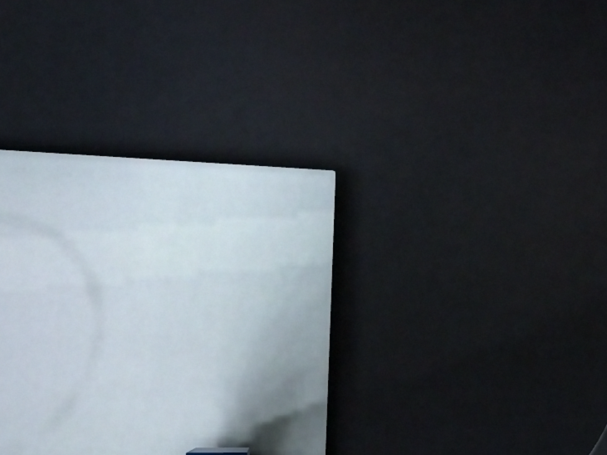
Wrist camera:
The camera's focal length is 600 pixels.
<question>Which one is farther, camera-wise: point <174, 442> or point <586, 85>? Use a full sentence.</question>
<answer>Given point <174, 442> and point <586, 85>, the farther one from the lens is point <586, 85>.</answer>
<question>How far away from the viewer does point <323, 339> sit? Report lengths in cm. Use a full sentence.</question>
<answer>By my estimate, point <323, 339> is 15.2 cm from the camera.</answer>
<question>camera to point <335, 31> distance pls
Report lengths in cm. Use a full sentence.</question>
<answer>Measured from the camera, point <335, 31> is 18.7 cm away.</answer>
<question>Is the distance from the camera to point <281, 360> greater than the distance to point <128, 75>? True or false?</question>
<answer>False</answer>
<question>Work out how far point <323, 339> is from point <586, 85>. Report lengths in cm. Use a full sentence.</question>
<answer>distance from point <323, 339> to point <586, 85> is roughly 11.2 cm</answer>
<question>From this vantage point, how far off is point <583, 295>? Report lengths in cm. Use a full sentence.</question>
<answer>From where the picture was taken, point <583, 295> is about 16.7 cm away.</answer>
